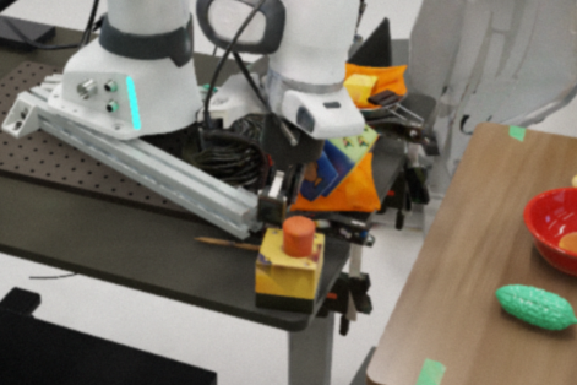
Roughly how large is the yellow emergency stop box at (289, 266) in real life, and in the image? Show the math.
Actual size ~ 11.3 cm
Edge pixels: (284, 311), (295, 215)
Apparent size = sqrt((295 - 284)**2 + (311 - 215)**2) = 97 px
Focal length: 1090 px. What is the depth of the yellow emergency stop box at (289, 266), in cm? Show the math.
Distance = focal length * actual size / apparent size = 1090 * 11.3 / 97 = 127.0 cm
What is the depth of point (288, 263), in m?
1.239
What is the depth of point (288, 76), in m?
1.209
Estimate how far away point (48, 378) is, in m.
1.962
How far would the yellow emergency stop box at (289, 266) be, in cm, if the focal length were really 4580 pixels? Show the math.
Distance = focal length * actual size / apparent size = 4580 * 11.3 / 97 = 533.5 cm
